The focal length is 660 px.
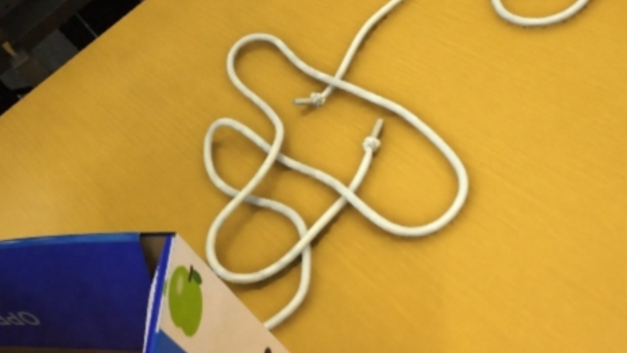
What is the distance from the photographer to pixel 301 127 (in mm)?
514

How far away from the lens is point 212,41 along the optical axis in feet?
2.02

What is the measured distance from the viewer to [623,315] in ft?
1.16

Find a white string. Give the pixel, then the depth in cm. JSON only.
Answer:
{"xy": [374, 144], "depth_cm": 46.5}

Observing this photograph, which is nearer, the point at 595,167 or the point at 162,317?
the point at 162,317

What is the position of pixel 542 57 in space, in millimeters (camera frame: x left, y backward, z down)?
(-162, -465, -85)

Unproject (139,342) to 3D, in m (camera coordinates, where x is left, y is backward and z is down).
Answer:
(0.067, -0.259, 0.064)

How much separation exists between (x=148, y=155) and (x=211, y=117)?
0.202 ft

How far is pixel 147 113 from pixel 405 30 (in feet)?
0.79

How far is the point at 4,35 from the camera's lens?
0.65 m

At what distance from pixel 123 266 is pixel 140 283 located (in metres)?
0.01

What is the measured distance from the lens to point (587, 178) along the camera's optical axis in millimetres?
404

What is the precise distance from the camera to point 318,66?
1.786 feet

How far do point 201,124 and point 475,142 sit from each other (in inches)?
9.17

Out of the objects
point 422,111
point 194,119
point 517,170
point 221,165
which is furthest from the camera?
point 194,119

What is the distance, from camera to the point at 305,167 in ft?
1.58

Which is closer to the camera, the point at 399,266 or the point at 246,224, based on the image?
the point at 399,266

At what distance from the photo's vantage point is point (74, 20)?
176.6cm
